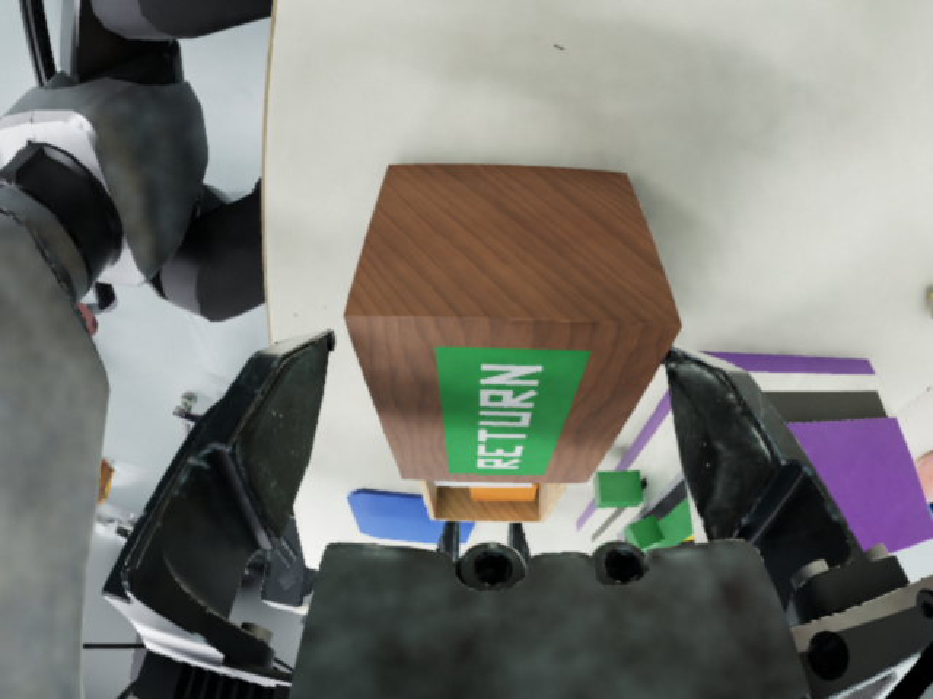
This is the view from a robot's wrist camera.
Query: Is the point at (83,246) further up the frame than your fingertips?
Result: yes
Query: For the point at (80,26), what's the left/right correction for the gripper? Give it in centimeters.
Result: 20.9 left
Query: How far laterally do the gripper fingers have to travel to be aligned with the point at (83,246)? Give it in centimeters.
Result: 20.0 left
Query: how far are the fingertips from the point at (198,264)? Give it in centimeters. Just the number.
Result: 27.0
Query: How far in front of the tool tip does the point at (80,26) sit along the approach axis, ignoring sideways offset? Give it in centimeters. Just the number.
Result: 10.5
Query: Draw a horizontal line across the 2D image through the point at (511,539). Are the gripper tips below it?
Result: no
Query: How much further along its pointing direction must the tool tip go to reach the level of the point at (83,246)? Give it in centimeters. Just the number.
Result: 7.1
